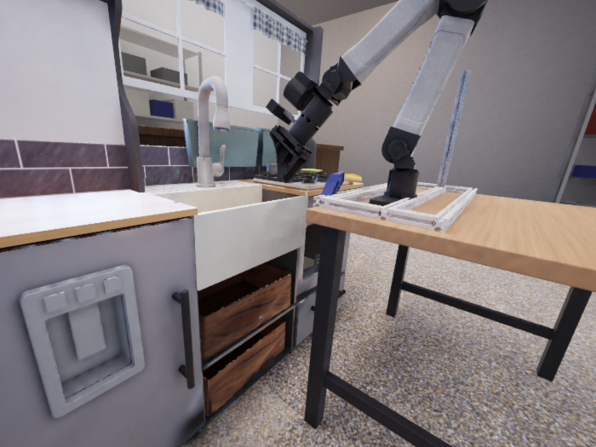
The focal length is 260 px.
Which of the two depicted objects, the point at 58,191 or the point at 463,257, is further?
the point at 58,191

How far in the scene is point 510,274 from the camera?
159.7 centimetres

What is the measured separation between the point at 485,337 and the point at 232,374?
0.942 meters

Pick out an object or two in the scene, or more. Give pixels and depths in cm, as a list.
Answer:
- tap spout (220, 119): 54.8 cm

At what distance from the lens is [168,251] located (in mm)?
419

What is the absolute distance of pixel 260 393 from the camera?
27.19 inches

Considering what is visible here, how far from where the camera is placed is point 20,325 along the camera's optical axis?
0.289m

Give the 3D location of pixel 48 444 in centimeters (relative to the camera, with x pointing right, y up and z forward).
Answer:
(-33.9, -30.0, 33.2)

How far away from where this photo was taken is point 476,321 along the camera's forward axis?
1.099 meters

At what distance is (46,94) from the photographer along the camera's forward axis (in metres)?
0.437

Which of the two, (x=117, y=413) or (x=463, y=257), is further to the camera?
(x=117, y=413)

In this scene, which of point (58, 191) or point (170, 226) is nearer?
point (170, 226)

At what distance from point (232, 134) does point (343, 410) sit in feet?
2.640

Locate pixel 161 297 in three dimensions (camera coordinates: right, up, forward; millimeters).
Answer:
(-229, -124, 425)

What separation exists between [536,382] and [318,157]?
4.051ft

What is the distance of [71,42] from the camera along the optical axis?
0.450 metres

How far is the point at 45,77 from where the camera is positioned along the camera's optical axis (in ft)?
1.418

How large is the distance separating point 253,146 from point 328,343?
1.989 ft
